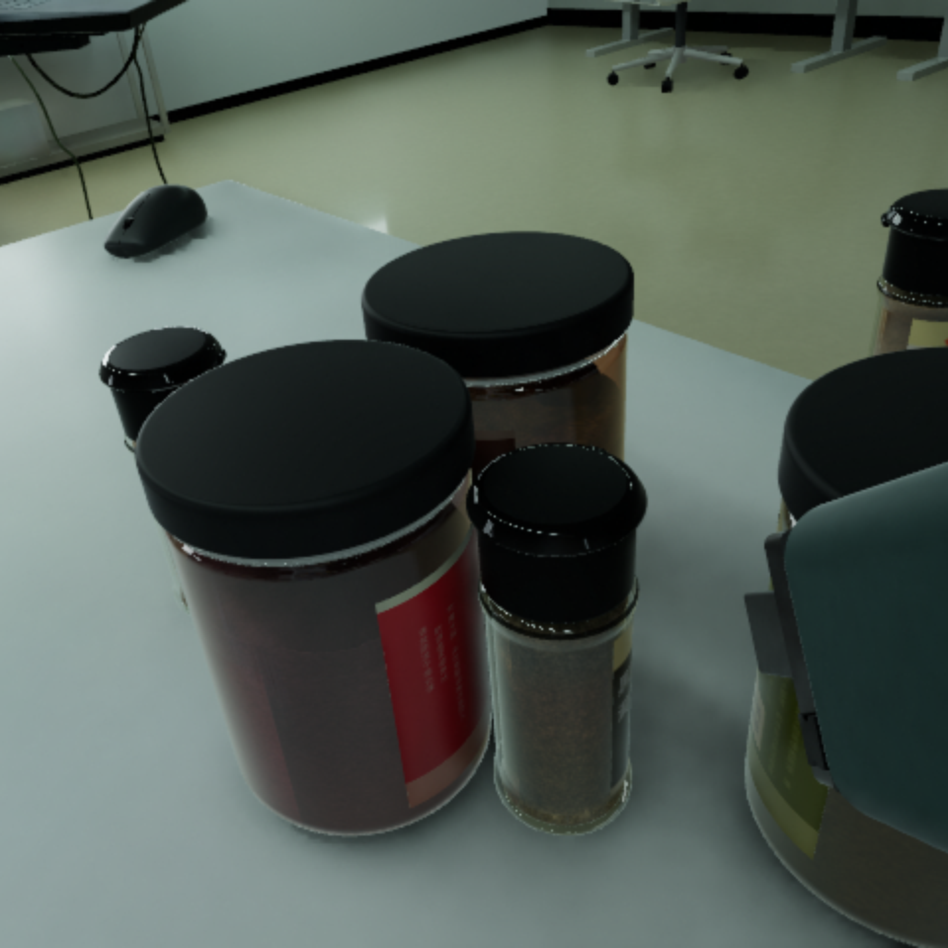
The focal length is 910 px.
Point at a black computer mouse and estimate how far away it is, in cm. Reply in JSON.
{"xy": [155, 220], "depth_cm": 73.3}
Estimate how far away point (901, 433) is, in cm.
18.8
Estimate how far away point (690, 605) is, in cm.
32.7
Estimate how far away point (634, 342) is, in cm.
50.3
